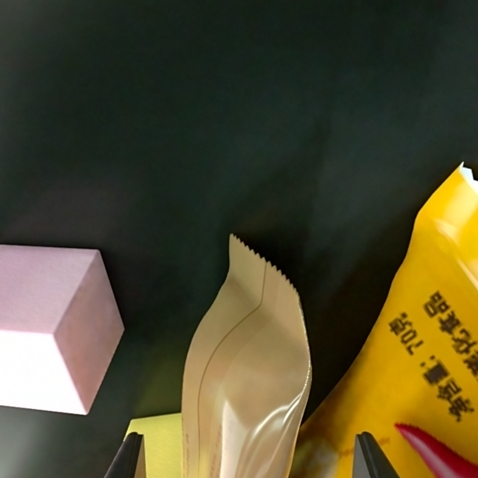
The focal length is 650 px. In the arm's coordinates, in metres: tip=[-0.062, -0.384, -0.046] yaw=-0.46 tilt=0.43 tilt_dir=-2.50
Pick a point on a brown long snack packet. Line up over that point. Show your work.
Brown long snack packet: at (270, 353)
Going straight down, the gripper lands at: (279, 313)
Error right in the picture ≈ 0.000 m
Error up in the picture ≈ -0.004 m
Picture right, in the arm's axes = (cos(yaw), sin(yaw)) = (cos(-0.46), sin(-0.46)) = (0.896, -0.444)
Picture up, in the arm's axes = (-sin(yaw), cos(yaw)) = (0.444, 0.896)
Move = error right * picture right + error up * picture up = 0.000 * (0.896, -0.444) + (-0.004) * (0.444, 0.896) = (-0.002, -0.004) m
New position = tip + move = (-0.062, -0.384) + (-0.002, -0.004) = (-0.064, -0.388) m
Distance to move = sqrt((-0.002)^2 + (-0.004)^2) = 0.004 m
Lined up before the move (within 0.02 m)? 0.004 < 0.02, so yes
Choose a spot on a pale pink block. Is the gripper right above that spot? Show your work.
Pale pink block: at (49, 299)
Going straight down, the gripper lands at: (279, 313)
Error right in the picture ≈ -0.063 m
Error up in the picture ≈ -0.015 m (measured parallel to the ground, though from here the point appears above the landing spot)
Picture right, in the arm's axes = (cos(yaw), sin(yaw)) = (cos(-0.46), sin(-0.46)) = (0.896, -0.444)
Picture up, in the arm's axes = (-sin(yaw), cos(yaw)) = (0.444, 0.896)
Move = error right * picture right + error up * picture up = -0.063 * (0.896, -0.444) + (-0.015) * (0.444, 0.896) = (-0.063, 0.015) m
New position = tip + move = (-0.062, -0.384) + (-0.063, 0.015) = (-0.125, -0.369) m
Distance to move = sqrt((-0.063)^2 + 0.015^2) = 0.065 m
Lined up (within 0.02 m)? 0.065 >= 0.02, so no
